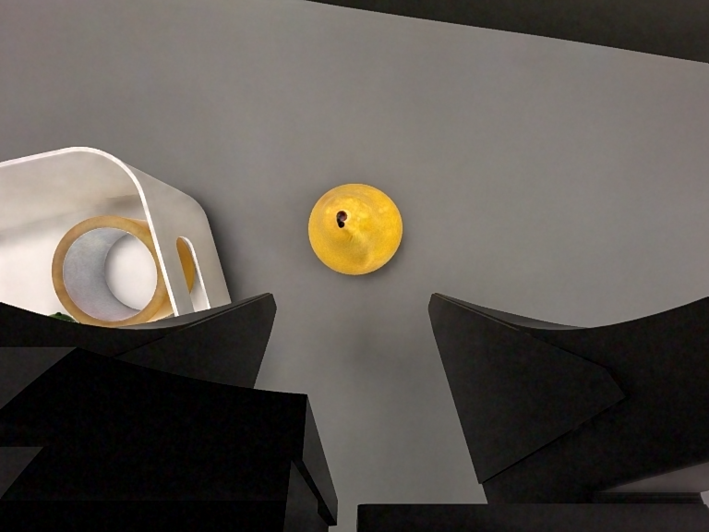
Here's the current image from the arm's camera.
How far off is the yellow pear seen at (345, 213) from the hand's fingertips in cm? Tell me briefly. My estimate: 6.5 cm.
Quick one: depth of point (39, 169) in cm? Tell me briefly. Approximately 18.5 cm.
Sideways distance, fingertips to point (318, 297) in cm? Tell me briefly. My estimate is 3.3 cm left.
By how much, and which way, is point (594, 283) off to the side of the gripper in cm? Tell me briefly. Maybe 23.5 cm right.
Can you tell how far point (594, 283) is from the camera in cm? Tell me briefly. Around 27.5 cm.
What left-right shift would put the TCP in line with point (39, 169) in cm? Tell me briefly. Just about 20.4 cm left.
